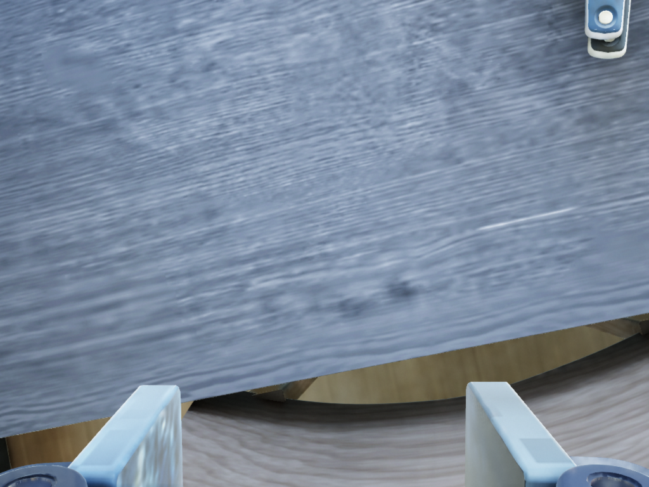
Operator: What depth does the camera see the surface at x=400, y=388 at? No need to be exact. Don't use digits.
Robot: One hundred twenty-five centimetres
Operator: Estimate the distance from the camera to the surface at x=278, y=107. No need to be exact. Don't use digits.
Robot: Fifty-one centimetres
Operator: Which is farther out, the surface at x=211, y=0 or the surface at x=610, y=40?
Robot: The surface at x=211, y=0
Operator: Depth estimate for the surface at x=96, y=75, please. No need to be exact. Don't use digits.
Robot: Fifty-three centimetres
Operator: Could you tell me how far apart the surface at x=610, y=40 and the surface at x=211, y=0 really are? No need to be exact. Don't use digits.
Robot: Thirty centimetres
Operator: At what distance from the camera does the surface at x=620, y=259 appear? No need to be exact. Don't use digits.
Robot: Forty-seven centimetres
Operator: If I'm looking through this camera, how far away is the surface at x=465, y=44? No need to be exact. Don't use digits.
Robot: Forty-nine centimetres
